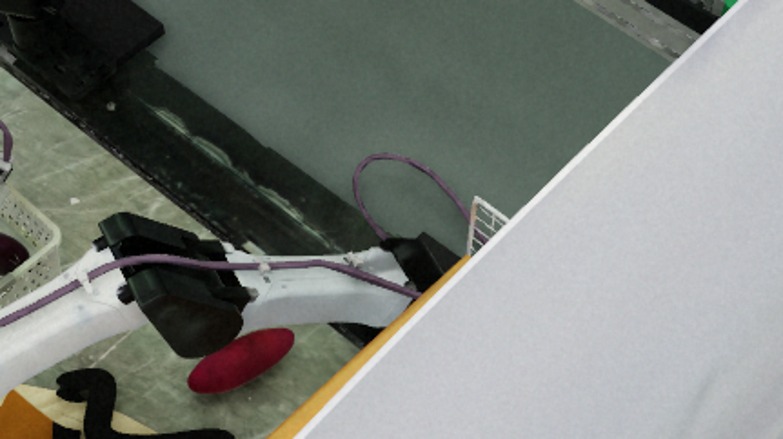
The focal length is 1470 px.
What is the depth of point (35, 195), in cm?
165.3
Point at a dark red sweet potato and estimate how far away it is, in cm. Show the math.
Location: (226, 370)
Edge pixels: (192, 390), (292, 330)
Apparent span = sqrt((292 - 192)^2 + (390 - 330)^2) = 117 px
Actual span ≈ 11.9 cm
Depth = focal length * actual span / apparent span = 1470 * 11.9 / 117 = 149.5 cm
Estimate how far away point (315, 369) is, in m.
1.518
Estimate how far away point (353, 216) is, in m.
1.614
